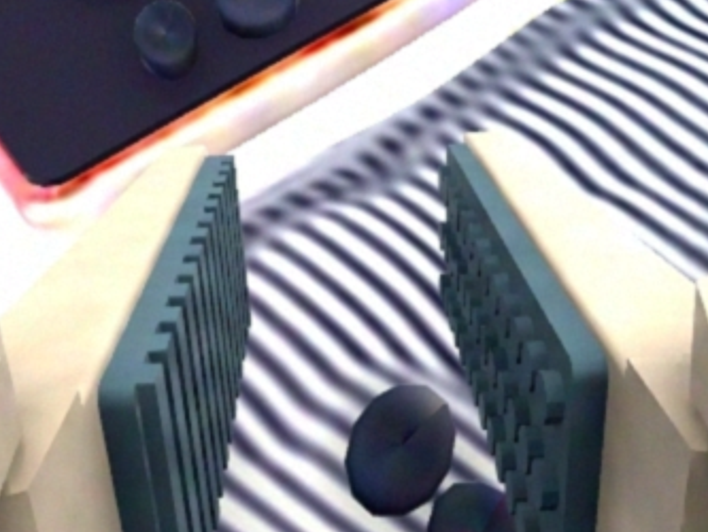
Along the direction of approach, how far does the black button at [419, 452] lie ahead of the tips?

9 mm

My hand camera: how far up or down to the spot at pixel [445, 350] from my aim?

25 mm down

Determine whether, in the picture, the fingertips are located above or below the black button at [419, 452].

above

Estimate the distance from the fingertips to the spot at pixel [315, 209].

48 mm

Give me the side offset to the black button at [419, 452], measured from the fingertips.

10 mm right

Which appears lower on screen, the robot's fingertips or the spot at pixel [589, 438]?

the spot at pixel [589, 438]

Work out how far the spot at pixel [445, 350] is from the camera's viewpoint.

135 mm

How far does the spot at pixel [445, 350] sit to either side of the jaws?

15 mm right

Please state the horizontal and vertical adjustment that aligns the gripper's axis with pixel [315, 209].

3 mm left, then 10 mm down

